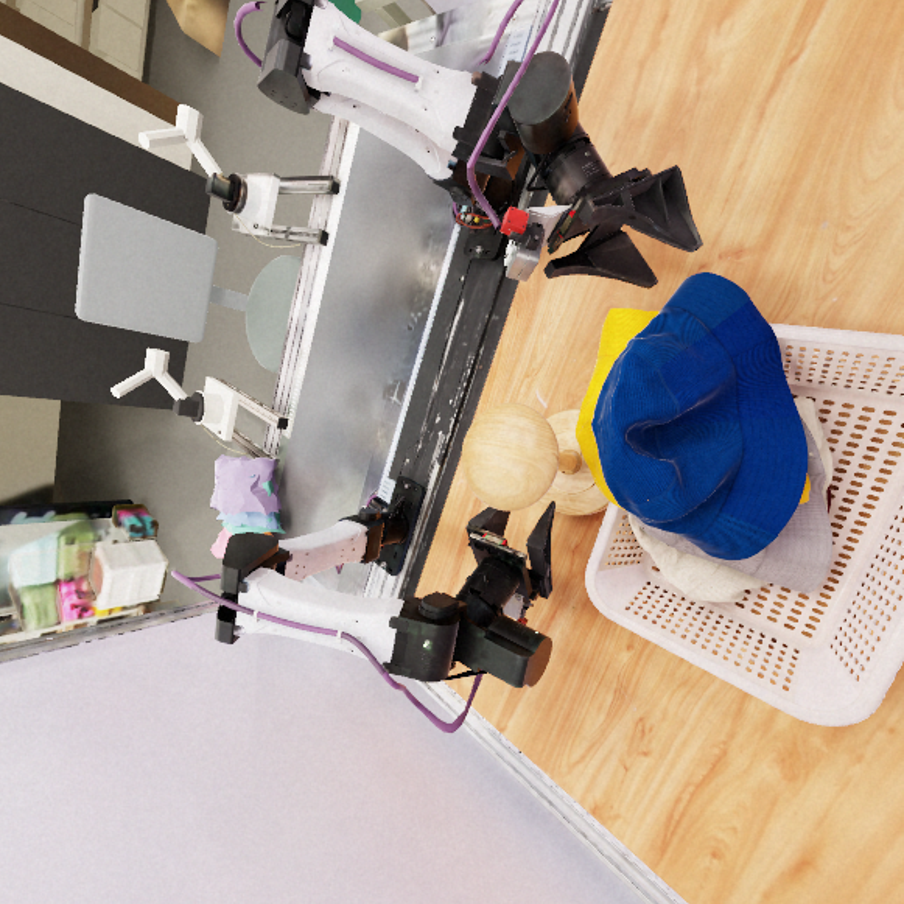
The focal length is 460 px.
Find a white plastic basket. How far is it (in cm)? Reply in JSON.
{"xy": [848, 700], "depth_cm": 41.7}
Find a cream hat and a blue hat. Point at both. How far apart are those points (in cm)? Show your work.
Cream hat: pixel (693, 581), depth ≈ 54.1 cm
Blue hat: pixel (736, 455), depth ≈ 44.1 cm
Gap across the image ≈ 14.7 cm
Depth gap = 54.1 - 44.1 = 10.0 cm
Total distance = √(gap across the image² + depth gap²) = √(14.7² + 10.0²) = 17.8 cm
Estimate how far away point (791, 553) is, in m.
0.472
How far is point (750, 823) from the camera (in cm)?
54.7
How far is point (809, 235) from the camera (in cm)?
50.7
